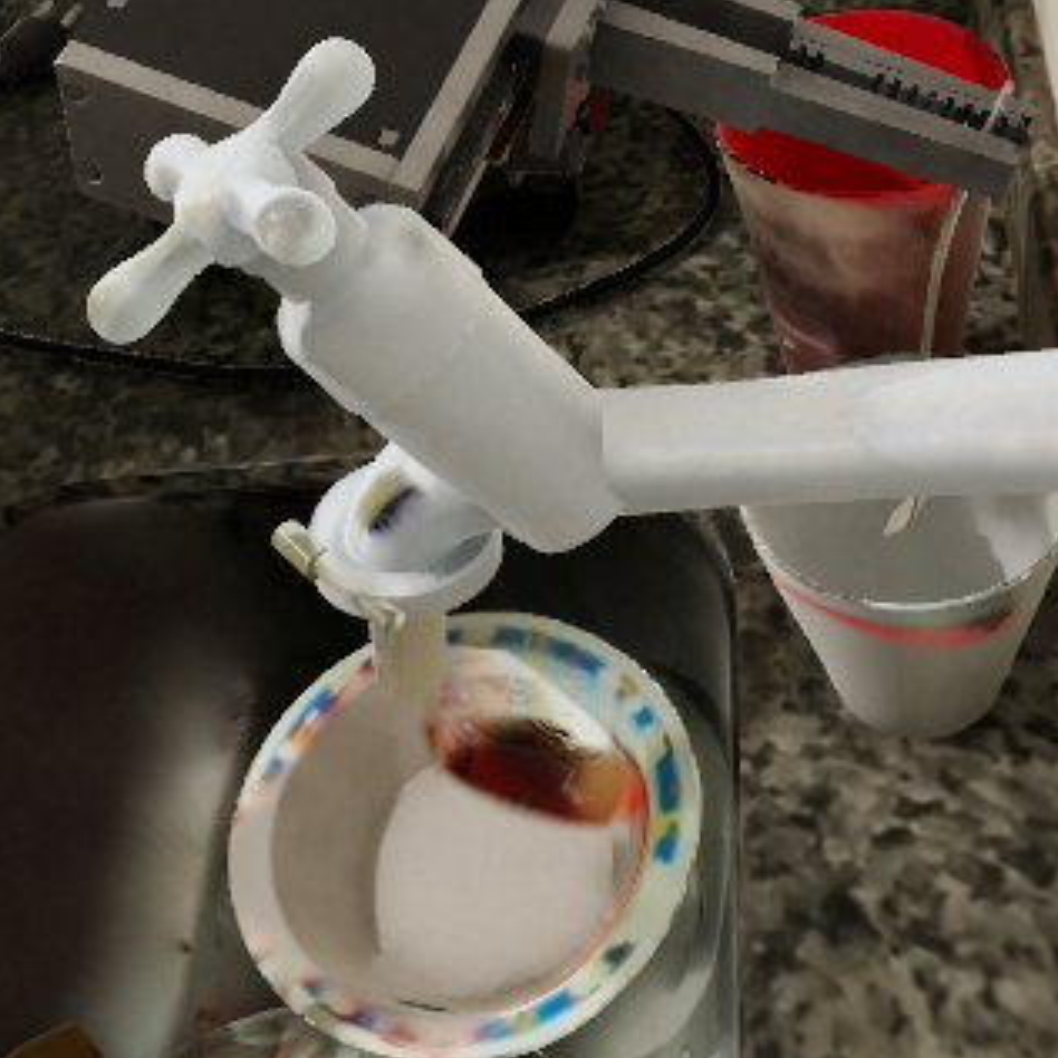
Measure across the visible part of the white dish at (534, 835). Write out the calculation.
True span: about 16.5 cm
Edge pixels: (360, 1047), (570, 626)
Span in pixels = sqrt((570 - 360)^2 + (1047 - 626)^2) = 470 px
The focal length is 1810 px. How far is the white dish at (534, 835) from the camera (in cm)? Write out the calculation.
Depth = focal length * true span / span in pixels = 1810 * 16.5 / 470 = 63.5 cm
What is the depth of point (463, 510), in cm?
29.0
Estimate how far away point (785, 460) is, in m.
0.280
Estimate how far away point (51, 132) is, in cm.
83.0
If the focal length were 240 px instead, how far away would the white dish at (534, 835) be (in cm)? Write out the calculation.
Depth = focal length * true span / span in pixels = 240 * 16.5 / 470 = 8.4 cm
